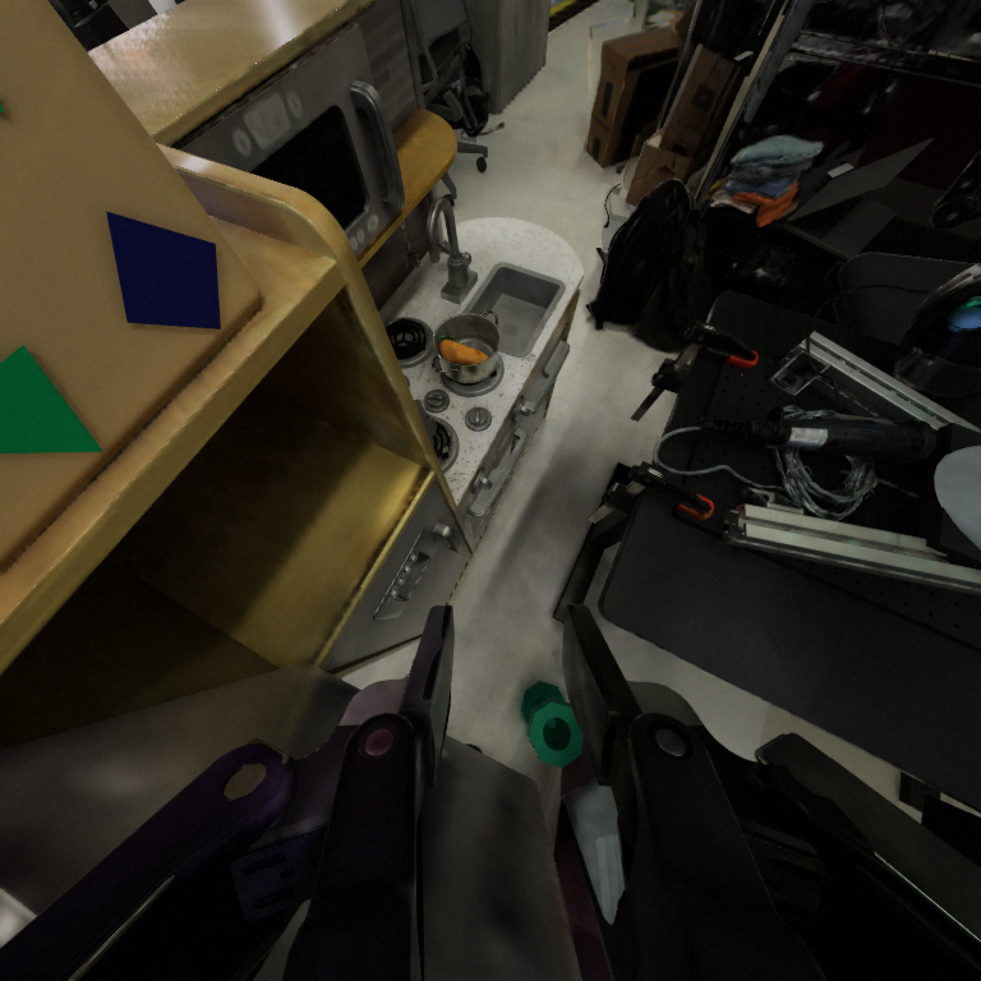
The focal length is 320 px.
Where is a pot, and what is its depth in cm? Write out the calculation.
Position in the image: (464, 328)
Edge pixels: (466, 313), (466, 382)
Size in pixels = 382 - 313 = 69 px
Physical size: about 13.8 cm
Distance = focal length * physical size / size in pixels = 320 * 13.8 / 69 = 64.0 cm
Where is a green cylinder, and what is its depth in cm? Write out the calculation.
Position in the image: (551, 736)
Edge pixels: (534, 684), (566, 764)
Size in pixels = sqrt((566 - 534)^2 + (764 - 684)^2) = 86 px
Physical size: about 23.1 cm
Distance = focal length * physical size / size in pixels = 320 * 23.1 / 86 = 86.0 cm
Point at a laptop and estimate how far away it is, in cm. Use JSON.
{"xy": [848, 215], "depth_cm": 100.1}
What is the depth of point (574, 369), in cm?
136.6
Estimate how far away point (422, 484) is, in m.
0.39
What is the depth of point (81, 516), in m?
0.11
